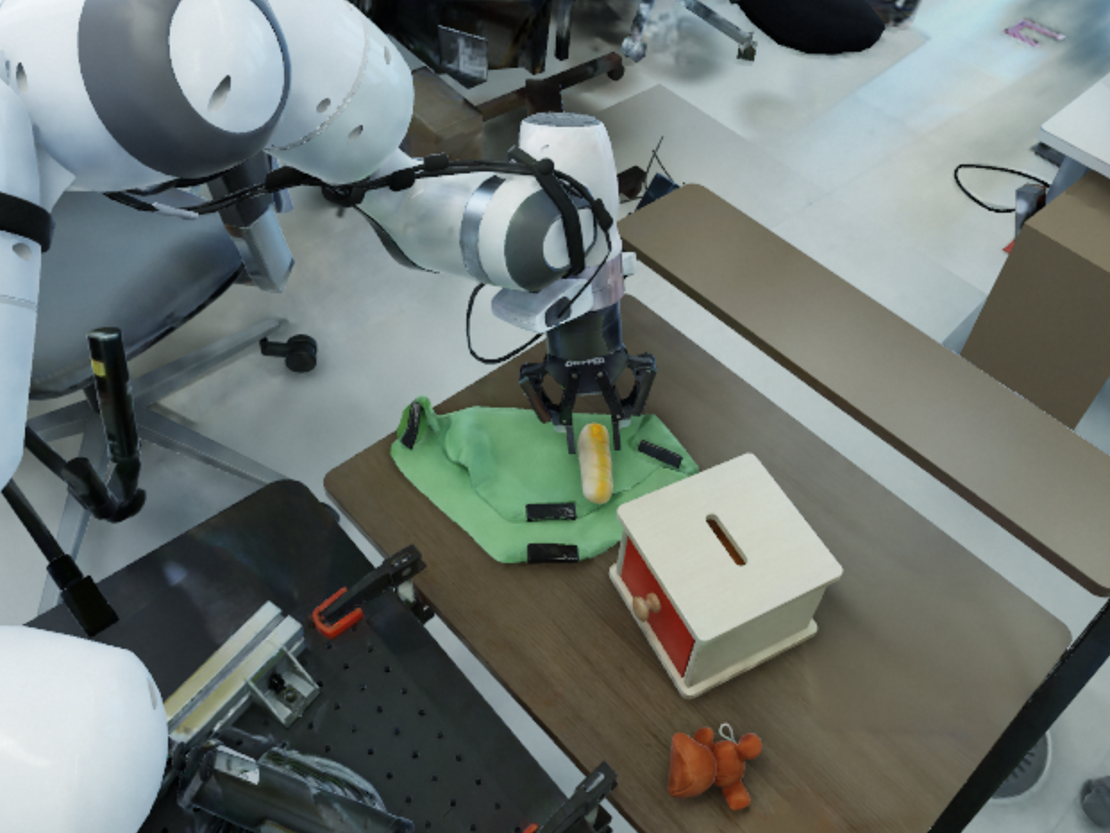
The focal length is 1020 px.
What is the width of the wooden toy coin box at pixel (x=672, y=581)?
Answer: 17.7 centimeters
How far back from the lens is the plush toy at pixel (x=717, y=767)?
Answer: 84.8 centimeters
